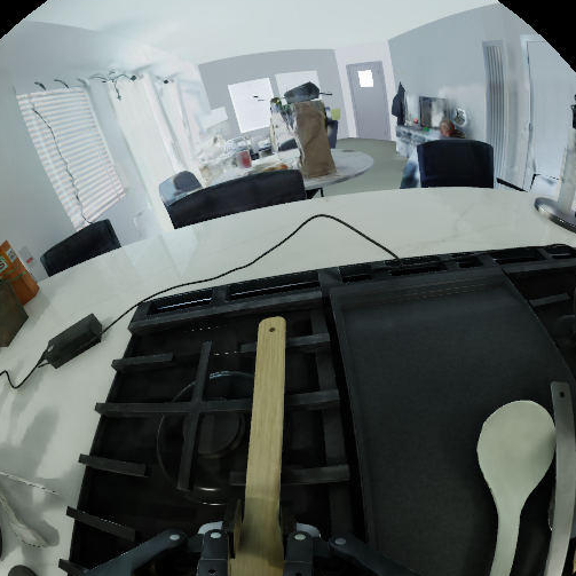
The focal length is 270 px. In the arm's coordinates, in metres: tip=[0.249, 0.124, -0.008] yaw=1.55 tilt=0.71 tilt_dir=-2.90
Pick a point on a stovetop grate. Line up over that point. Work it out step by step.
Stovetop grate: at (332, 402)
Where the gripper would land: (280, 516)
Error right in the image ≈ 0.052 m
Error up in the image ≈ 0.083 m
Image right, in the arm's axes = (cos(yaw), sin(yaw)) = (cos(1.55), sin(1.55)) = (0.021, 1.000)
Image up, in the arm's axes = (-sin(yaw), cos(yaw)) = (-1.000, 0.021)
Move = error right × image right + error up × image up = 0.052 × (0.021, 1.000) + 0.083 × (-1.000, 0.021) = (-0.082, 0.054) m
Target = tip + move = (0.249, 0.124) + (-0.082, 0.054) = (0.167, 0.178) m
Distance to move = √((-0.082)² + 0.054²) = 0.098 m
Lined up to begin with (within 0.02 m)? 0.098 ≥ 0.02, so no
